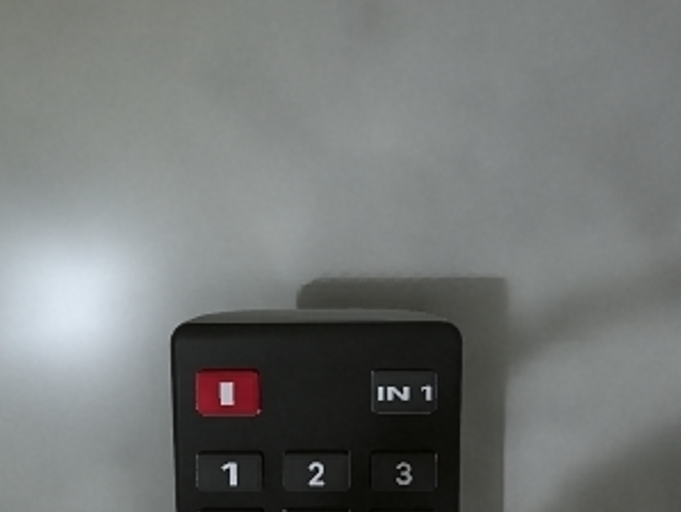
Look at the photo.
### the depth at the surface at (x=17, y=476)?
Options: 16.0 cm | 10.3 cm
10.3 cm

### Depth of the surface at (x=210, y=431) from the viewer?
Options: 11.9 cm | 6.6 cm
6.6 cm

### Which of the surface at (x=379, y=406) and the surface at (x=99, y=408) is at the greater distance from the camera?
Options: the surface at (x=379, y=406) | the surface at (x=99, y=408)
the surface at (x=99, y=408)

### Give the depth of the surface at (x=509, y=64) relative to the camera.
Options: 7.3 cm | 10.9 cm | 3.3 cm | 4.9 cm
10.9 cm

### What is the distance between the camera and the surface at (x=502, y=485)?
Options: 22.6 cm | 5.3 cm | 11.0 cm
11.0 cm

